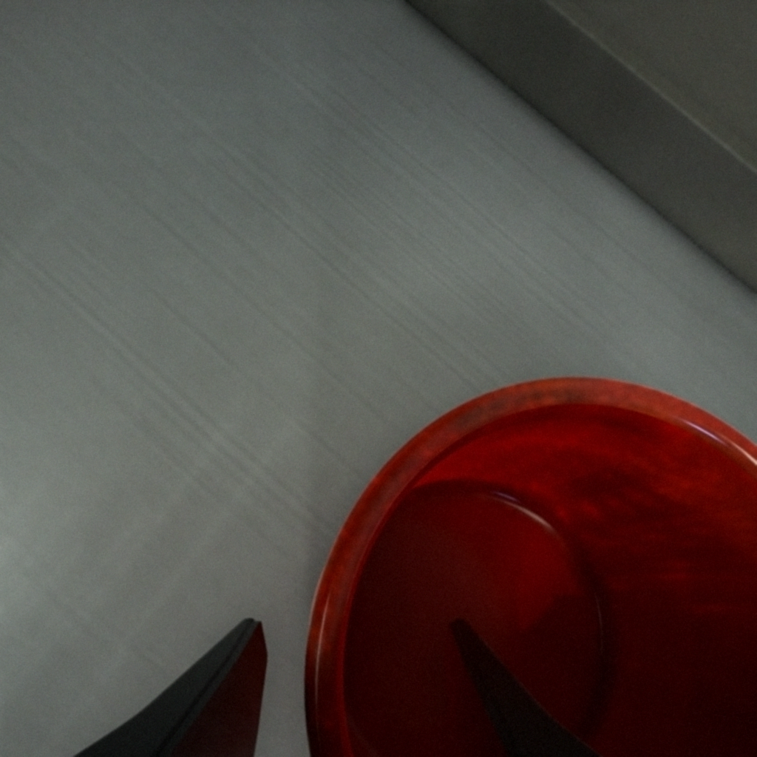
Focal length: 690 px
What's the along-axis gap between the gripper tips and the spot at (x=307, y=443)? Use a full sentence.
In the gripper's forward direction, the gap from the tips to the spot at (x=307, y=443) measures 71mm.
How far ahead, along the approach direction, is the spot at (x=370, y=421) from the gripper fingers? Use a full sentence.
In the gripper's forward direction, the gap from the tips to the spot at (x=370, y=421) measures 78mm.
Find the depth of the spot at (x=47, y=441). Use a full sentence.
The image puts the spot at (x=47, y=441) at a depth of 175mm.
Does the spot at (x=307, y=443) appear on the right-hand side relative to the gripper? (yes/no)
no
how much do we shift the wrist sideways to center the fingers on the spot at (x=47, y=441)
Use a full sentence.
Taken left-right from the claw, the spot at (x=47, y=441) is located 80mm to the left.
